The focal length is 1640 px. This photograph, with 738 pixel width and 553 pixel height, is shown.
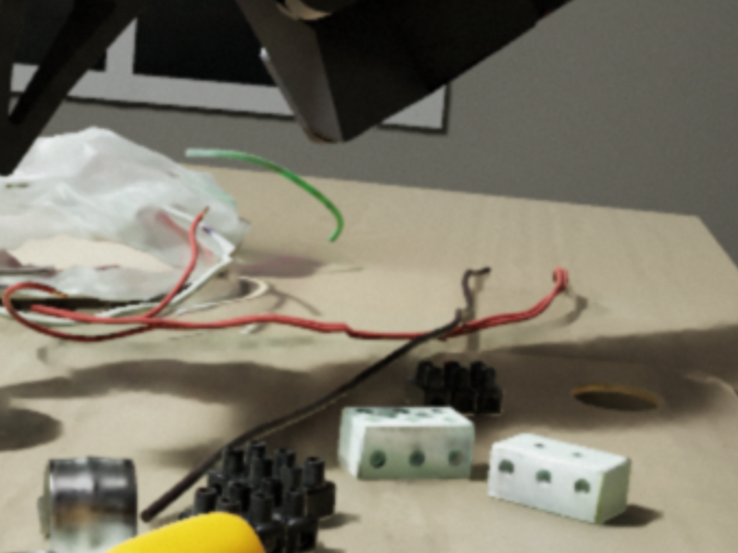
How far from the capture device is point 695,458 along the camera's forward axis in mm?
564

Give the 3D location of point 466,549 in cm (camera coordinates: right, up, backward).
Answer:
(2.7, -7.4, -44.6)

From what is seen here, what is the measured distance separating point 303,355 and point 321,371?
22 mm

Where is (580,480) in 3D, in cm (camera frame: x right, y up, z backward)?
(6.2, -6.0, -47.9)

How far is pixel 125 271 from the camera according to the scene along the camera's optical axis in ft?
2.416

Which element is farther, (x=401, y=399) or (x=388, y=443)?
(x=401, y=399)

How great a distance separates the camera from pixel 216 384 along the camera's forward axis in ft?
2.002

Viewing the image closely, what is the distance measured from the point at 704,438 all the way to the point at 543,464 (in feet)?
0.426

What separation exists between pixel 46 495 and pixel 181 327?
0.789 feet

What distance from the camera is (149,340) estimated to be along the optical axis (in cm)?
66.9

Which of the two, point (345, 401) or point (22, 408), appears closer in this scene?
point (22, 408)

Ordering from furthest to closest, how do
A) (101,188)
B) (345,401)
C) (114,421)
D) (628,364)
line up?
(101,188) → (628,364) → (345,401) → (114,421)

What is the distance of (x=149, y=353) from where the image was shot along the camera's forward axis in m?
0.650

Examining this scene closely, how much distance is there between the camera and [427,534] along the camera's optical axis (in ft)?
1.496

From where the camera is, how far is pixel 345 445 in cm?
51.3

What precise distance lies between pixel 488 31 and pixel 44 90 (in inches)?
9.07

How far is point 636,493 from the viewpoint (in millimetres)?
515
